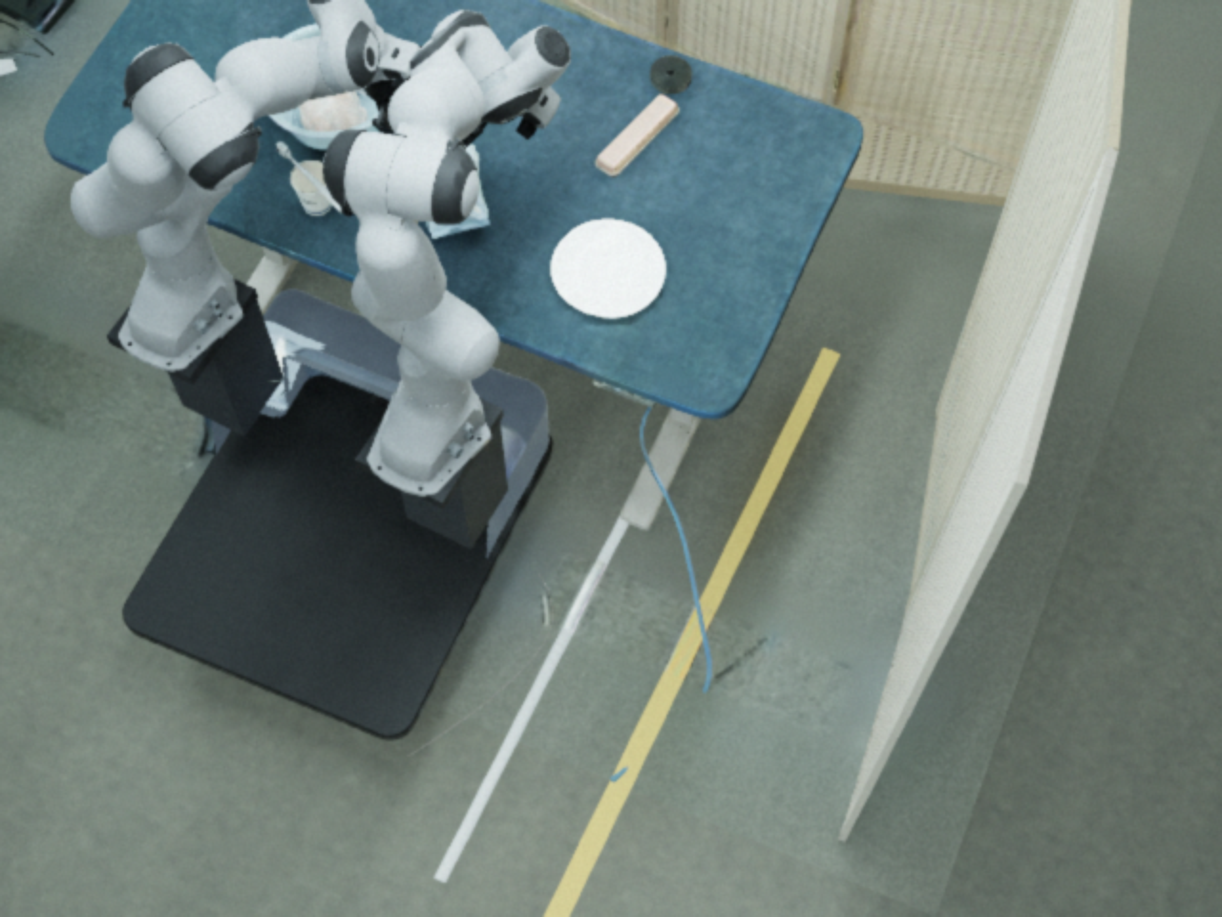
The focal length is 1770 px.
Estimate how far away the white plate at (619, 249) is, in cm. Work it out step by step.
Real size: about 21.0 cm
Edge pixels: (549, 268), (666, 268)
Apparent size = 666 - 549 = 117 px
Distance = focal length * real size / apparent size = 1770 * 21.0 / 117 = 317.7 cm
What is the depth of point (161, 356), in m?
3.050
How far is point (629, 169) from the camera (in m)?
3.320
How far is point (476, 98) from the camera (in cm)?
255.8
